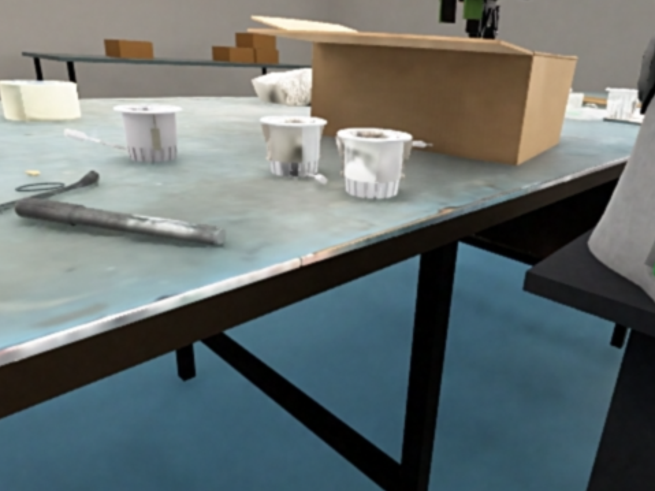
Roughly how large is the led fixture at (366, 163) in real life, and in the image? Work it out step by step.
Physical span ~ 5.5 cm
Opposite edges: (341, 163), (403, 163)
Apparent span = 403 - 341 = 62 px
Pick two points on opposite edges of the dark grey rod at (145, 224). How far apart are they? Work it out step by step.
Physical span ~ 10.6 cm
Opposite edges: (68, 214), (225, 236)
Apparent span = sqrt((225 - 68)**2 + (236 - 214)**2) = 159 px
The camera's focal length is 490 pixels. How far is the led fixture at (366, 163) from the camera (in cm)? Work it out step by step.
Depth = focal length * physical span / apparent span = 490 * 5.5 / 62 = 43.5 cm
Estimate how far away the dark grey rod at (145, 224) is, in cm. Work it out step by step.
Depth = focal length * physical span / apparent span = 490 * 10.6 / 159 = 32.7 cm
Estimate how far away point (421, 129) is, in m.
0.66
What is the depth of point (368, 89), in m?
0.68
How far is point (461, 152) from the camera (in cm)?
64.0
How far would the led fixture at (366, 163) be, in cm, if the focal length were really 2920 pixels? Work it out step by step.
Depth = focal length * physical span / apparent span = 2920 * 5.5 / 62 = 259.0 cm
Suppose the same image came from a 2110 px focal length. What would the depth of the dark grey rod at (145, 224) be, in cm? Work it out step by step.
Depth = focal length * physical span / apparent span = 2110 * 10.6 / 159 = 140.7 cm
